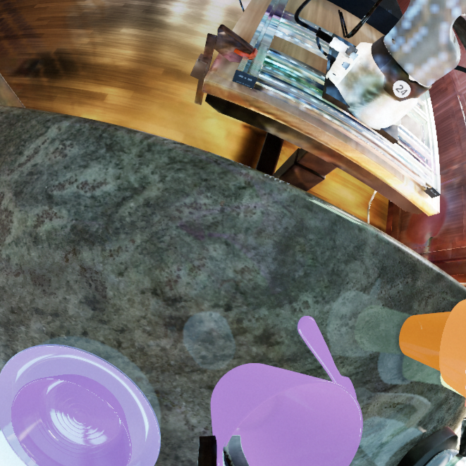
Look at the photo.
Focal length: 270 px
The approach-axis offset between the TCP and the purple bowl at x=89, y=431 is 128 millimetres.
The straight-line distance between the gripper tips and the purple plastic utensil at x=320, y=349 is 199 millimetres.
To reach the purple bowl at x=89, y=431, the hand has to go left.
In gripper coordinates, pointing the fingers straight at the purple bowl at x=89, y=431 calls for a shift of 124 millimetres left and 73 millimetres down.
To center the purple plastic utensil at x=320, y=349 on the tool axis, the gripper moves 122 millimetres right and 12 millimetres up.
